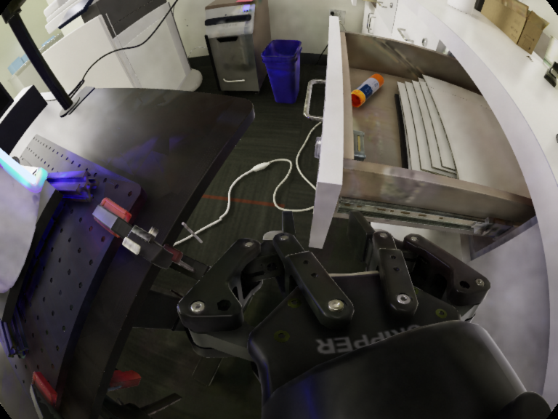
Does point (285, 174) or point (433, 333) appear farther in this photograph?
point (285, 174)

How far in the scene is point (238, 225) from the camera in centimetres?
105.4

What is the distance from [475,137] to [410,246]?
343mm

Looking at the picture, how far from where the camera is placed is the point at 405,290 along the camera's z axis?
0.245 feet

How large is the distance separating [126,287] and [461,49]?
0.54 meters

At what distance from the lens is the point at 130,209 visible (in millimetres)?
184

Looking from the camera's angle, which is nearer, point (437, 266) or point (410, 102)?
point (437, 266)

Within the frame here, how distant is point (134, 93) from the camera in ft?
0.99

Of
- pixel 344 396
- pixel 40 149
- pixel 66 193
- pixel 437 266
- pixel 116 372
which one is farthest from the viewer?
pixel 40 149

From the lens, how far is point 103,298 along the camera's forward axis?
0.16m

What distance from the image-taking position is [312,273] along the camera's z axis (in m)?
0.09

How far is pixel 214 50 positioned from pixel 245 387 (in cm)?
176.4

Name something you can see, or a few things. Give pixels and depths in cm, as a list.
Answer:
- blue recycling bin [278, 60]: 108.6 cm
- glue stick [370, 84]: 35.1 cm

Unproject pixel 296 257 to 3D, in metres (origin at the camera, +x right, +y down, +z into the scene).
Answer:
(0.007, 0.020, 0.097)

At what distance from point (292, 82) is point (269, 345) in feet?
4.64

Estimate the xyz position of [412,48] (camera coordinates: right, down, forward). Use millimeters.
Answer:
(268, -324, 338)

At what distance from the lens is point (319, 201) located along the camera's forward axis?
19.7 cm

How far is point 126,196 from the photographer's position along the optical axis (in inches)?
7.50
